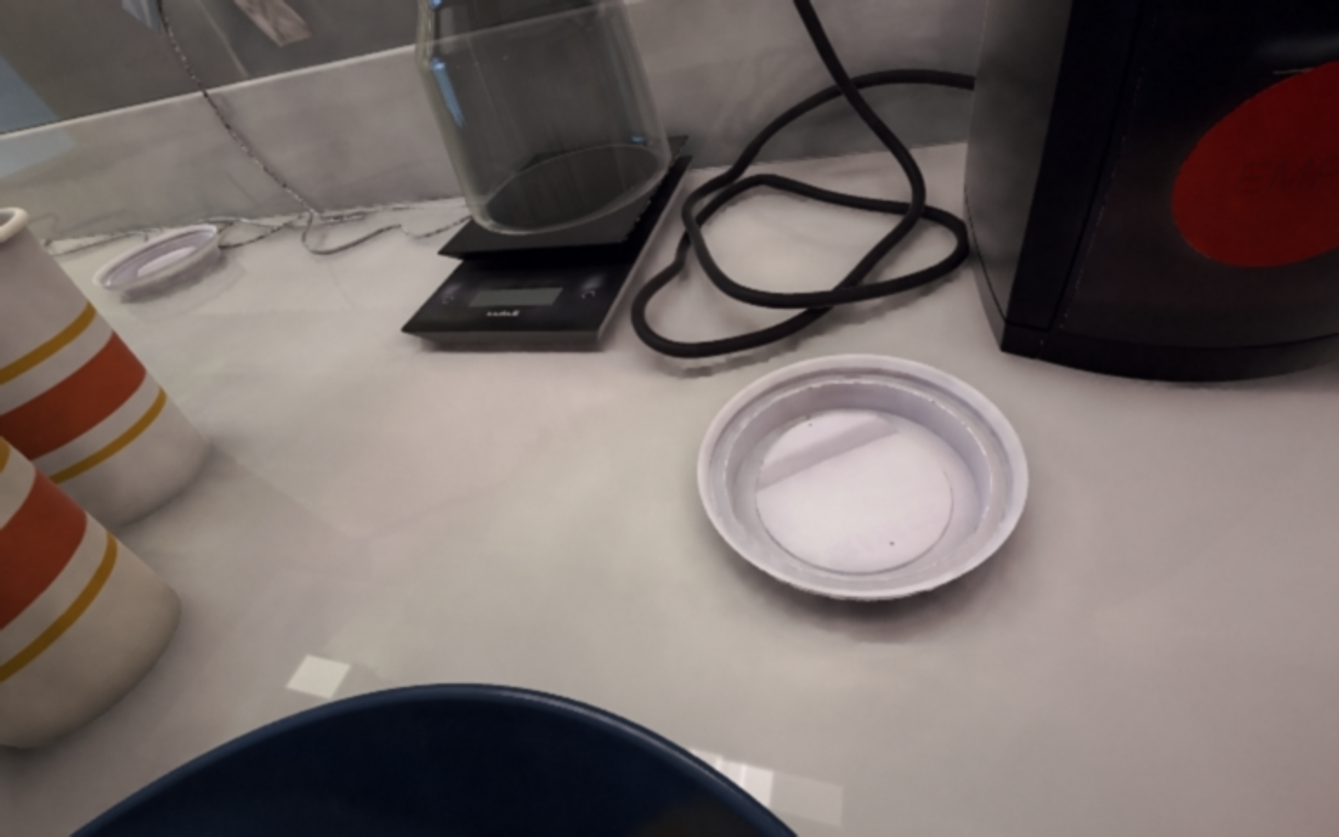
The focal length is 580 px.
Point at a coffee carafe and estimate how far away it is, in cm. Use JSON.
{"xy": [569, 82], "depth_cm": 27.0}
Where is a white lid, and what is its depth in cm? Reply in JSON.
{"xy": [916, 476], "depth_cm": 18.5}
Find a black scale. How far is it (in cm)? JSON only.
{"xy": [579, 299], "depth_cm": 28.1}
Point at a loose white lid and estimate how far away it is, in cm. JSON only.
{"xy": [166, 271], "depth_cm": 44.4}
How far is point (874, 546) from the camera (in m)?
0.17
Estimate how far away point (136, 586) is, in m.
0.20
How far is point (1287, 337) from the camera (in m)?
0.17
